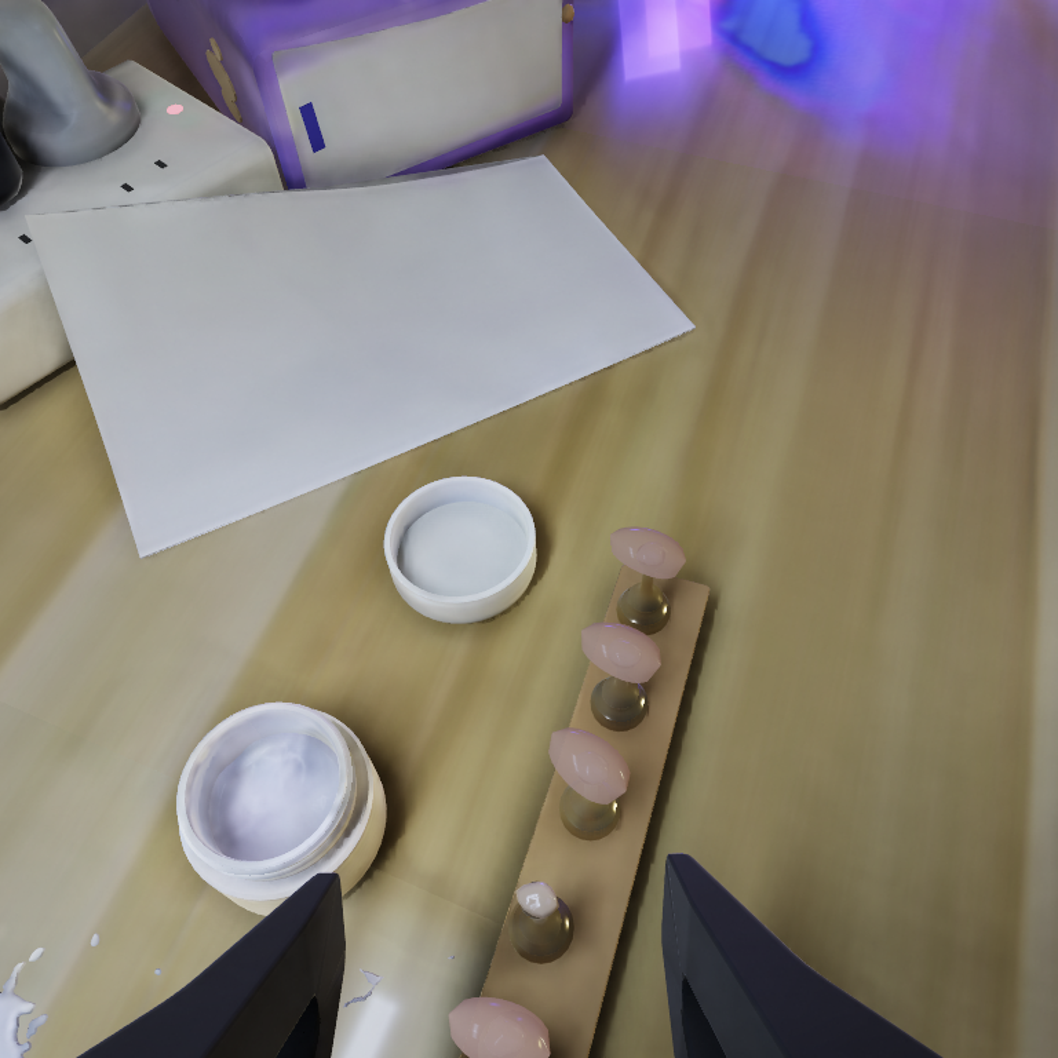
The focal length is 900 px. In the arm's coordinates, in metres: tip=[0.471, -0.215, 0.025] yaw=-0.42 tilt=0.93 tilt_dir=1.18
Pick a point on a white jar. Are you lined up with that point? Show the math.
White jar: pixel (299, 792)
Going straight down, the gripper lands at: (517, 955)
Error right in the image ≈ -0.040 m
Error up in the image ≈ 0.027 m
Image right, in the arm's axes = (cos(yaw), sin(yaw)) = (cos(-0.42), sin(-0.42)) = (0.913, -0.408)
Image up, in the arm's axes = (-sin(yaw), cos(yaw)) = (0.408, 0.913)
Move = error right × image right + error up × image up = -0.040 × (0.913, -0.408) + 0.027 × (0.408, 0.913) = (-0.026, 0.041) m
New position = tip + move = (0.471, -0.215) + (-0.026, 0.041) = (0.445, -0.174) m
Length of the move = √((-0.026)² + 0.041²) = 0.049 m
Lined up (within 0.02 m)? 0.049 ≥ 0.02, so no
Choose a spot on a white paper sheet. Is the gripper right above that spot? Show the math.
White paper sheet: pixel (251, 400)
Going straight down, the gripper lands at: (517, 955)
Error right in the image ≈ -0.069 m
Error up in the image ≈ 0.131 m
Image right, in the arm's axes = (cos(yaw), sin(yaw)) = (cos(-0.42), sin(-0.42)) = (0.913, -0.408)
Image up, in the arm's axes = (-sin(yaw), cos(yaw)) = (0.408, 0.913)
Move = error right × image right + error up × image up = -0.069 × (0.913, -0.408) + 0.131 × (0.408, 0.913) = (-0.010, 0.148) m
New position = tip + move = (0.471, -0.215) + (-0.010, 0.148) = (0.461, -0.067) m
Length of the move = √((-0.010)² + 0.148²) = 0.148 m
Lined up (within 0.02 m)? 0.148 ≥ 0.02, so no
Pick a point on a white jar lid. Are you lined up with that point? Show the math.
White jar lid: pixel (431, 559)
Going straight down, the gripper lands at: (517, 955)
Error right in the image ≈ -0.021 m
Error up in the image ≈ 0.083 m
Image right, in the arm's axes = (cos(yaw), sin(yaw)) = (cos(-0.42), sin(-0.42)) = (0.913, -0.408)
Image up, in the arm's axes = (-sin(yaw), cos(yaw)) = (0.408, 0.913)
Move = error right × image right + error up × image up = -0.021 × (0.913, -0.408) + 0.083 × (0.408, 0.913) = (0.015, 0.084) m
New position = tip + move = (0.471, -0.215) + (0.015, 0.084) = (0.486, -0.131) m
Length of the move = √(0.015² + 0.084²) = 0.085 m
Lined up (within 0.02 m)? 0.085 ≥ 0.02, so no
